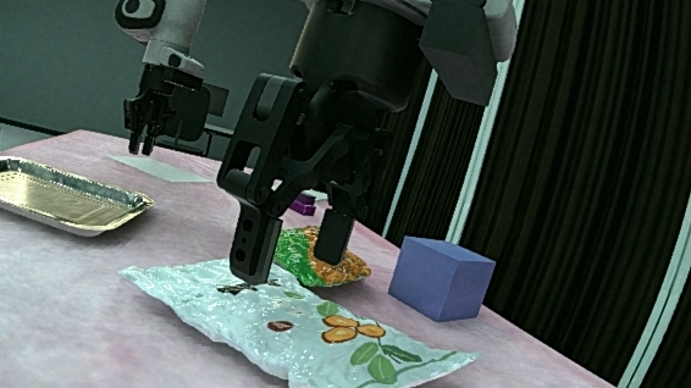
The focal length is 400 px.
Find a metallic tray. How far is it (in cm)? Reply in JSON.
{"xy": [25, 182], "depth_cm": 35.9}
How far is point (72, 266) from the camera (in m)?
0.24
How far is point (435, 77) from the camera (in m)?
1.40
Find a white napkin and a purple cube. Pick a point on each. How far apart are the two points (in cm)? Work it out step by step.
White napkin: pixel (160, 172), depth ≈ 71.5 cm
Purple cube: pixel (438, 265), depth ≈ 40.3 cm
Difference across the image ≈ 52.0 cm
Depth difference = 71.5 − 40.3 = 31.2 cm
Straight-line distance = √(difference across the image² + depth difference²) = √(52.0² + 31.2²) = 60.6 cm
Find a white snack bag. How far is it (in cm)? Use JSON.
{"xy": [297, 333], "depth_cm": 21.9}
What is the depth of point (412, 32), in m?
0.21
